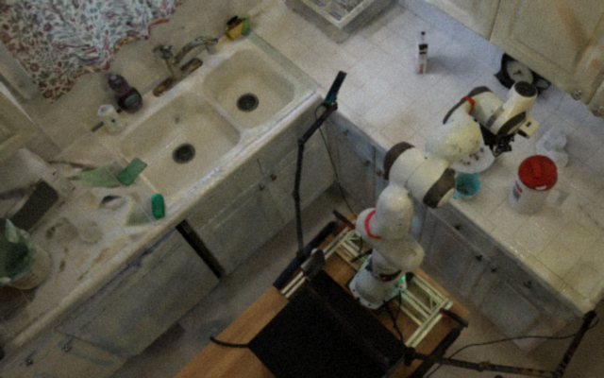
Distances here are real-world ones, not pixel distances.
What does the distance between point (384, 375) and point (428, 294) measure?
1.327 feet

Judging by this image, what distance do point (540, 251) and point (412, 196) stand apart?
719 millimetres

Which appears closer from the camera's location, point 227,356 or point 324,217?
point 227,356

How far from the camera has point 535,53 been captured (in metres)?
1.70

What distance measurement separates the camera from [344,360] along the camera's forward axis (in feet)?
5.78

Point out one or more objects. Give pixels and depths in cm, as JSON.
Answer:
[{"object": "counter door", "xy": [436, 236], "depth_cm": 249.9}, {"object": "sink door", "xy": [247, 229], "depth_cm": 273.4}, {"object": "dish soap bottle", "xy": [133, 98], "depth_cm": 242.0}, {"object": "dishwasher door", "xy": [186, 277], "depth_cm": 262.3}]

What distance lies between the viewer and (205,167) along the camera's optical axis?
2.54 meters

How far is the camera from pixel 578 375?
8.585ft

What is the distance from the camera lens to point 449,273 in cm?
268.2

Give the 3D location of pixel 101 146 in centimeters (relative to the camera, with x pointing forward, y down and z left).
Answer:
(242.3, -18.8, 89.8)

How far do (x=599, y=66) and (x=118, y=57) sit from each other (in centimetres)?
182.4

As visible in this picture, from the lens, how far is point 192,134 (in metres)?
2.64

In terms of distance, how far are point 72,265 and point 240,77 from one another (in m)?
1.19

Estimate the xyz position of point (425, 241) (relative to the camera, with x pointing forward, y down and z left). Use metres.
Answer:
(2.648, 0.256, -0.603)

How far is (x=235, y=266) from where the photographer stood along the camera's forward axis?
9.555 ft

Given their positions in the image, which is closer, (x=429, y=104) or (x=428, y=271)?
(x=429, y=104)

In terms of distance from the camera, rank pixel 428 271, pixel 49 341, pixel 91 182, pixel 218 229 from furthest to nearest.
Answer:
pixel 428 271
pixel 218 229
pixel 91 182
pixel 49 341

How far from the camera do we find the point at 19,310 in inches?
83.26
